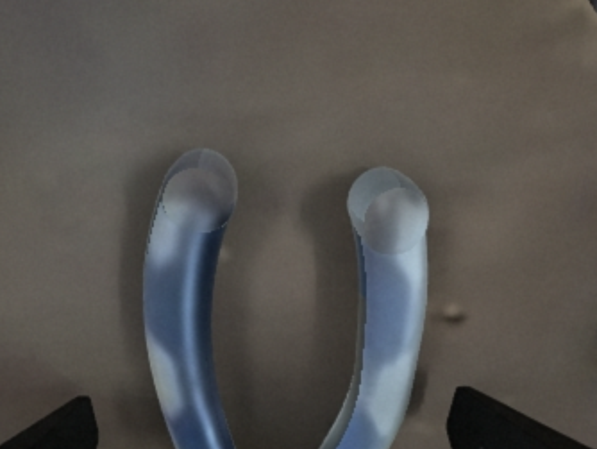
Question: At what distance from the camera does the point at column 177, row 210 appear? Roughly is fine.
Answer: around 8 centimetres

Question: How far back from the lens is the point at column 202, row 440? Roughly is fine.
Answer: around 10 centimetres

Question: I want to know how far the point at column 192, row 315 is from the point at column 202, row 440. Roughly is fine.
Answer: around 3 centimetres

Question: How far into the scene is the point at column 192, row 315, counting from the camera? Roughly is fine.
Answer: around 9 centimetres

